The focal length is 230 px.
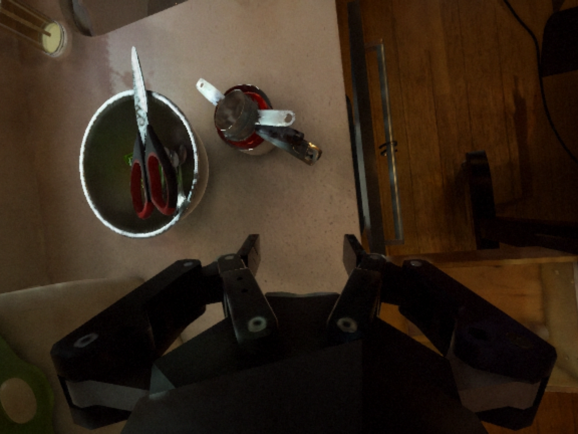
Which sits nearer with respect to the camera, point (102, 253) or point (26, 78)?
point (102, 253)

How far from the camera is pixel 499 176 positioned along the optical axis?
995 millimetres

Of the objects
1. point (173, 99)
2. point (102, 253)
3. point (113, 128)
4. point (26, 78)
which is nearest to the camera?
point (113, 128)

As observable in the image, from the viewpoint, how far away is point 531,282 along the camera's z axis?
500 mm

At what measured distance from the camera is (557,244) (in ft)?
1.494

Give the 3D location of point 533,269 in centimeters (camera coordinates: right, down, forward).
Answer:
(55.9, 12.1, 49.8)

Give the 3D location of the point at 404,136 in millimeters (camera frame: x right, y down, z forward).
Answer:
(571, -394, 1103)

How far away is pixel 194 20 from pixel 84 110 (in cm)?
26.6

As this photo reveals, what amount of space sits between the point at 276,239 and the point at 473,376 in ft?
0.968

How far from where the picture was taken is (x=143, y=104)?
303mm

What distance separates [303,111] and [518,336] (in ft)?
1.067

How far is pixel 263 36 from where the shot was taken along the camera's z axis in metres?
0.340

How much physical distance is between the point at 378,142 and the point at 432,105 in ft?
0.937

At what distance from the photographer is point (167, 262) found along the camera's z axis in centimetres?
41.0

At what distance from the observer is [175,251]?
40.4 centimetres

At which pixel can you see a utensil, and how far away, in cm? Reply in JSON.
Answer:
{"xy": [147, 154], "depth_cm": 29.8}

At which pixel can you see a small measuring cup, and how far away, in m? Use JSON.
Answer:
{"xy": [226, 119], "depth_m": 0.317}

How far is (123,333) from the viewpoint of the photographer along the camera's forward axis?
0.073 m

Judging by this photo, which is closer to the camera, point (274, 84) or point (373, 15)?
point (274, 84)
